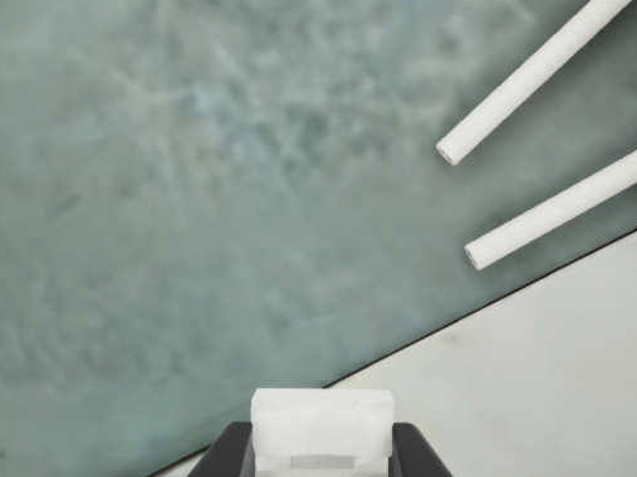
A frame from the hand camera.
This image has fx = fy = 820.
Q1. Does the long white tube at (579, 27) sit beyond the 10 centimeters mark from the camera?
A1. yes

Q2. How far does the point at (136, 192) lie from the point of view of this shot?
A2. 17.6 centimeters

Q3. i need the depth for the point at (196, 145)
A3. 17.6 centimeters

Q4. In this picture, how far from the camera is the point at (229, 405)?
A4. 17.4 centimeters

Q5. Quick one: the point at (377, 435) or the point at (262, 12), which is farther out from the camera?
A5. the point at (262, 12)

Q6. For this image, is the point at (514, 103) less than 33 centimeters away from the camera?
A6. yes

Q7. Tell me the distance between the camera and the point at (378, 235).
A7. 17.4 centimeters

